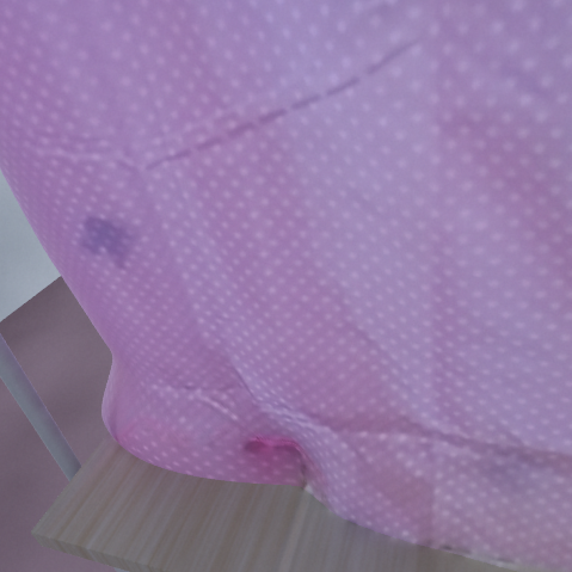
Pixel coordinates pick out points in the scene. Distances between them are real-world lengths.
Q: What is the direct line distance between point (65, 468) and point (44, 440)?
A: ~5.0 cm
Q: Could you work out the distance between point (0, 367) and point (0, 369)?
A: ~0.3 cm
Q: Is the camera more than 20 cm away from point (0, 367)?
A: Yes
